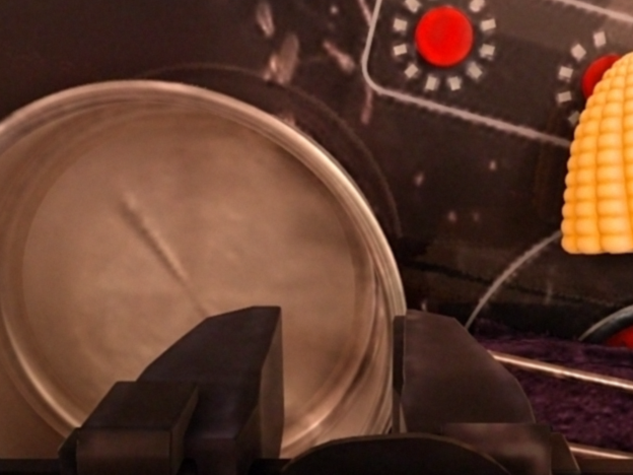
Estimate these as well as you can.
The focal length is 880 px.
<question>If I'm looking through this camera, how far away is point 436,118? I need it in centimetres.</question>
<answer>Approximately 18.9 cm.</answer>
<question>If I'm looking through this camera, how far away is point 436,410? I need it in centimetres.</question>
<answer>Approximately 10.0 cm.</answer>
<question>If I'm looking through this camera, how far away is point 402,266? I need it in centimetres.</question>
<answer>Approximately 19.7 cm.</answer>
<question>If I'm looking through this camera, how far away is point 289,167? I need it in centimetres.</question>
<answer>Approximately 19.3 cm.</answer>
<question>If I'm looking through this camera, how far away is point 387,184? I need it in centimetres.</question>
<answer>Approximately 19.3 cm.</answer>
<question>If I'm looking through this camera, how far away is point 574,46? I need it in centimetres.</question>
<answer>Approximately 18.3 cm.</answer>
